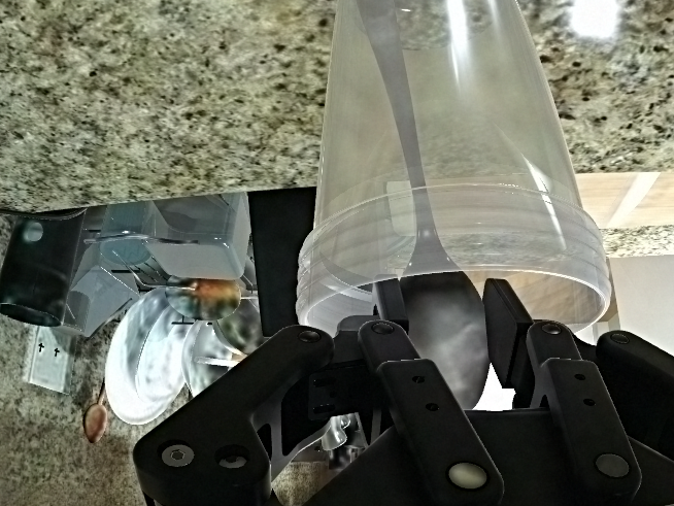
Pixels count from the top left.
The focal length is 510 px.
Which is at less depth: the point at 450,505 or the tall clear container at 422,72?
The point at 450,505.
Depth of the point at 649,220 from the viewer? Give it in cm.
About 66.3 cm.
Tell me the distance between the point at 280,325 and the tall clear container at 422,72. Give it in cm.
About 40.8 cm.
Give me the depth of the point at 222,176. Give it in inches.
About 17.1 in.
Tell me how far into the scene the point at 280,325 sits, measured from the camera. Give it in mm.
About 520 mm.
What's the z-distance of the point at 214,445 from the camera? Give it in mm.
About 81 mm.
